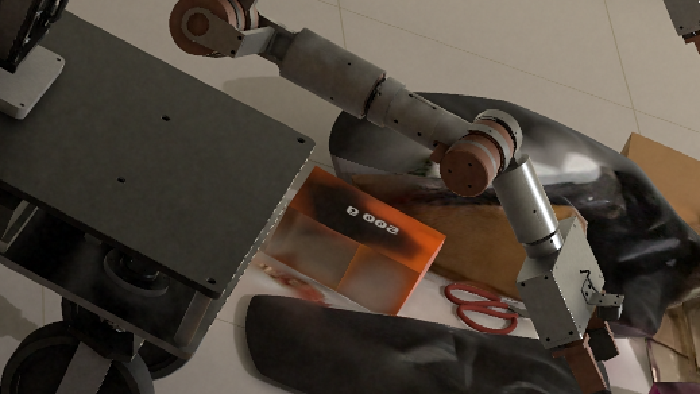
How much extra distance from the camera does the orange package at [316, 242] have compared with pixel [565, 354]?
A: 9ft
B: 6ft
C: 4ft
C: 4ft
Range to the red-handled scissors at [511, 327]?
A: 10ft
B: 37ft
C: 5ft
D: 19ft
D: 19ft
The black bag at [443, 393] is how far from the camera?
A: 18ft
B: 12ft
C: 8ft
A: 18ft
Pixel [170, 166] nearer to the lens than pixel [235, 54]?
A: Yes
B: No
B: No
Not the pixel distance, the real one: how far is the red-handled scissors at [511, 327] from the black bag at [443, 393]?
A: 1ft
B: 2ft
A: 1ft
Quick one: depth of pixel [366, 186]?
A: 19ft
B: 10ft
A: 19ft
